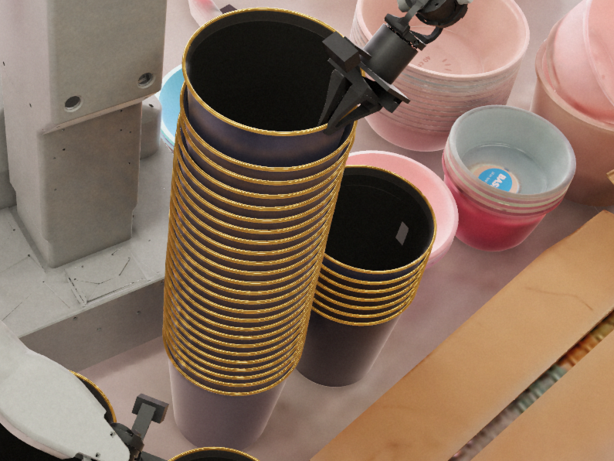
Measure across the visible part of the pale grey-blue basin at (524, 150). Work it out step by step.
Physical span ≈ 27.1 cm
Edges: (450, 132), (574, 173)
Span in pixels = sqrt((574 - 450)^2 + (173 - 132)^2) = 131 px
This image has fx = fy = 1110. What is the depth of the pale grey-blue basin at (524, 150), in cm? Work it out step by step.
Distance from the camera = focal length * physical span / span in pixels = 1110 * 27.1 / 131 = 229.6 cm
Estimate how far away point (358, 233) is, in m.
2.133
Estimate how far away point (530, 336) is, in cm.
209.0
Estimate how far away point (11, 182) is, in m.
1.995
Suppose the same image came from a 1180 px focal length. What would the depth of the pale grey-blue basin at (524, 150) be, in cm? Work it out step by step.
Distance from the camera = focal length * physical span / span in pixels = 1180 * 27.1 / 131 = 244.1 cm
